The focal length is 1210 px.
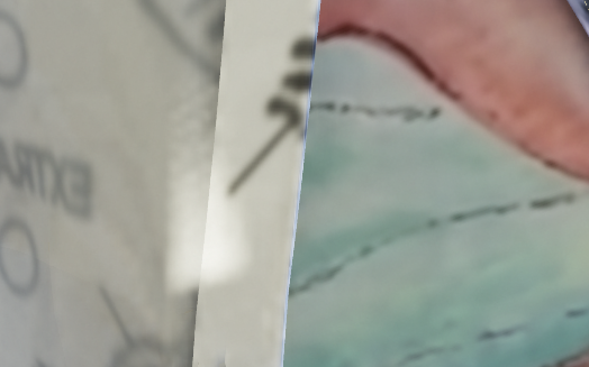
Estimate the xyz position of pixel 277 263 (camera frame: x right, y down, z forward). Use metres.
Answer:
(-0.002, 0.007, 0.107)

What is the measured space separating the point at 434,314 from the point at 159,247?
3.66 inches

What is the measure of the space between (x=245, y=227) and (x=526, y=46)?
86mm

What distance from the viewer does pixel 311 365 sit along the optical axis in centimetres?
19.5

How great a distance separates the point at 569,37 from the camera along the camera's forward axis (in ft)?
0.59

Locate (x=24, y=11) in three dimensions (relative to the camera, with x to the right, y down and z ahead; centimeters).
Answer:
(-2.7, -1.7, 12.1)

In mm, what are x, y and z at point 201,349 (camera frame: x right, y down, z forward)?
(-8, 14, 105)

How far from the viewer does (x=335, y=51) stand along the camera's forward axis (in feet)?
0.58

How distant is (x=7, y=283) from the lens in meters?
0.13

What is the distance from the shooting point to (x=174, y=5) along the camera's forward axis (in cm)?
11.2

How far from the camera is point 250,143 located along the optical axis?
108 mm

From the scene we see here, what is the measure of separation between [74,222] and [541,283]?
10.0 cm

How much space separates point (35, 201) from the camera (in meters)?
0.13

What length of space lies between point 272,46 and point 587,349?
115 millimetres

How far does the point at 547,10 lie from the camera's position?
17.9 centimetres

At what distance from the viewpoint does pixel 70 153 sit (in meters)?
0.12
